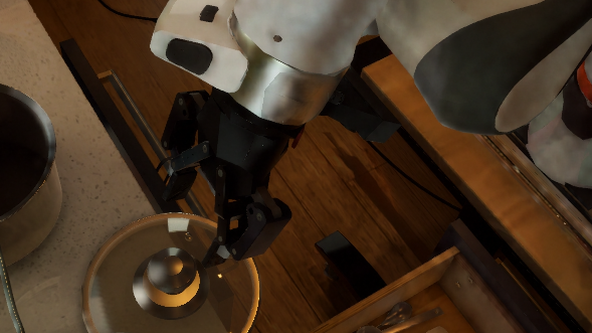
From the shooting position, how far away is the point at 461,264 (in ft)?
3.387

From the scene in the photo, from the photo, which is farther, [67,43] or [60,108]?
[67,43]

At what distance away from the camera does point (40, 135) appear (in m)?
0.732

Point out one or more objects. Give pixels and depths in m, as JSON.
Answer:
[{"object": "spoon", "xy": [396, 311], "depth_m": 1.067}]

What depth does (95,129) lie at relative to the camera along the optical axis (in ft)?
2.686

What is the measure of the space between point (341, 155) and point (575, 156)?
1025 mm

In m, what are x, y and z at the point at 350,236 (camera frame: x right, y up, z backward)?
(0.136, -0.177, -1.829)

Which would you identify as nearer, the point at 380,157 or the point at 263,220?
the point at 263,220

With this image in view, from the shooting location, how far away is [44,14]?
6.976ft

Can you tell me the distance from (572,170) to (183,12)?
2.228 feet

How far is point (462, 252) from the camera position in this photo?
1038 millimetres

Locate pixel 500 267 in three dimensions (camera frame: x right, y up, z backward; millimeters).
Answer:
(282, -139, -1007)

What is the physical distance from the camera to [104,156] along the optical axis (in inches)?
31.50

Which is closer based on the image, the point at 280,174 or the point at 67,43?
the point at 67,43

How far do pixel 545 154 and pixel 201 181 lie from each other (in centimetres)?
104.6

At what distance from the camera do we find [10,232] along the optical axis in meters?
0.662

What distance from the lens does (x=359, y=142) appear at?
6.550ft

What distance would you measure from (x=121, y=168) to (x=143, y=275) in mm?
153
